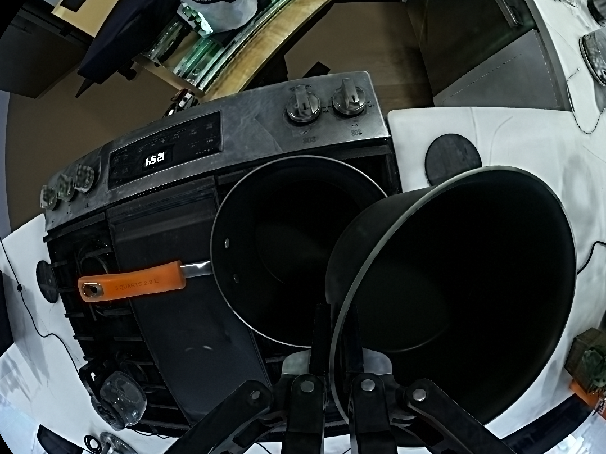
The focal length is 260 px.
Q: I need to line up with the cast iron grate @ (386,149). How far sideways? Answer in millimeters. Tell me briefly.
A: 78 millimeters to the right, roughly.
Q: In this wrist-cam shot, is the dark pot @ (295,237) on the left or the right side of the fingers? Tell me briefly.
A: My answer: left.
Q: How much does the wrist need to advance for the fingertips to be even with the cast iron grate @ (386,149)? Answer in millimeters. Tell me briefly.
A: 283 millimeters or so.
